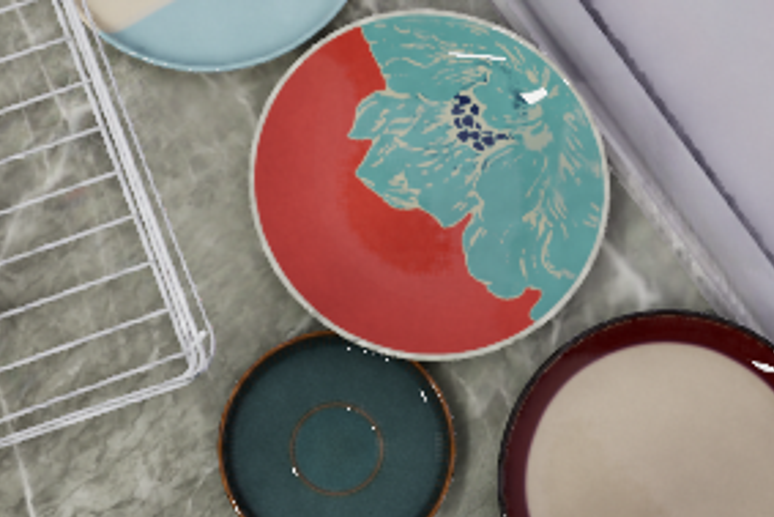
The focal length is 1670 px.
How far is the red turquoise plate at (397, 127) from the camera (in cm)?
100.2
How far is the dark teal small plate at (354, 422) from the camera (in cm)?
99.8
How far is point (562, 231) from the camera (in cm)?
100.8
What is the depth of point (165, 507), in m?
1.004
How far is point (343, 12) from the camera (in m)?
1.037
